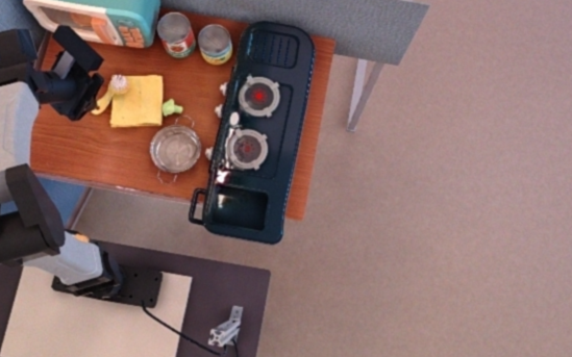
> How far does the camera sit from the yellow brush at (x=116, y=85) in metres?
1.21 m
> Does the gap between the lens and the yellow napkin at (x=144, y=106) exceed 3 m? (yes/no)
No
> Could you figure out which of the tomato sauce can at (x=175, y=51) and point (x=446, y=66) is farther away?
Point (x=446, y=66)
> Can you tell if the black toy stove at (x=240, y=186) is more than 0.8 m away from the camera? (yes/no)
Yes
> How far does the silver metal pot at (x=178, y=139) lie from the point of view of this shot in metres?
1.23 m
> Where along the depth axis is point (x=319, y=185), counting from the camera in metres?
1.95 m
